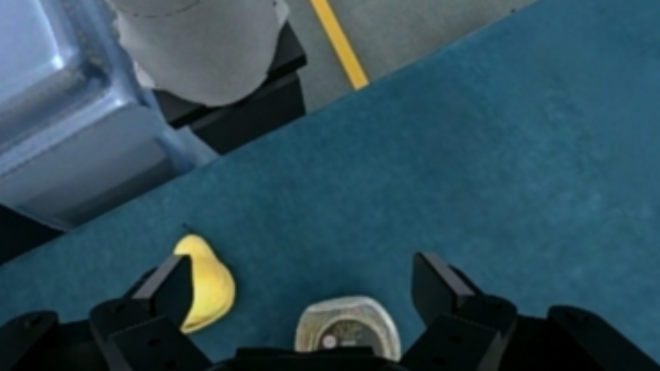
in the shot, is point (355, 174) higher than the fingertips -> yes
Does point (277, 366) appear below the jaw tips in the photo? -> yes
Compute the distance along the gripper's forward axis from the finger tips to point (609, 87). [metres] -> 0.270 m
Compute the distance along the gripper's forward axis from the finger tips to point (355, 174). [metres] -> 0.260 m
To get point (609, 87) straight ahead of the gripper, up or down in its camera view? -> up
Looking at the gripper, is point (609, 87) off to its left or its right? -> right
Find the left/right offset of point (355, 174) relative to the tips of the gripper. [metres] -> right by 0.060 m
